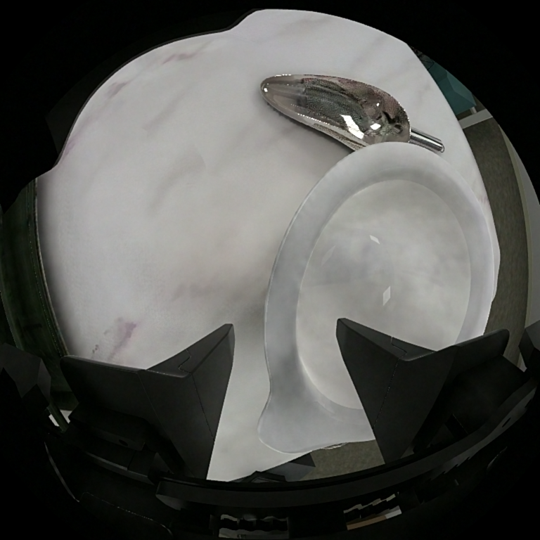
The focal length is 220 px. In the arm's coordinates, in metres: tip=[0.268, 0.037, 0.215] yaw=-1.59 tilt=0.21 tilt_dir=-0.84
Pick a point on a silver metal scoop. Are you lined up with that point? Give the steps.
Silver metal scoop: pixel (354, 122)
Going straight down, the gripper lands at: (257, 287)
Offset right in the image ≈ 0.129 m
Offset up in the image ≈ 0.201 m
Image right, in the arm's axes = (cos(yaw), sin(yaw)) = (cos(-1.59), sin(-1.59)) = (-0.019, -1.000)
Image up, in the arm's axes = (-sin(yaw), cos(yaw)) = (1.000, -0.019)
Move = offset right × image right + offset up × image up = 0.129 × (-0.019, -1.000) + 0.201 × (1.000, -0.019) = (0.199, -0.133) m
New position = tip + move = (0.268, 0.037) + (0.199, -0.133) = (0.467, -0.096) m
Distance to move = √(0.199² + (-0.133)²) = 0.239 m
Lined up (within 0.02 m)? 0.239 ≥ 0.02, so no
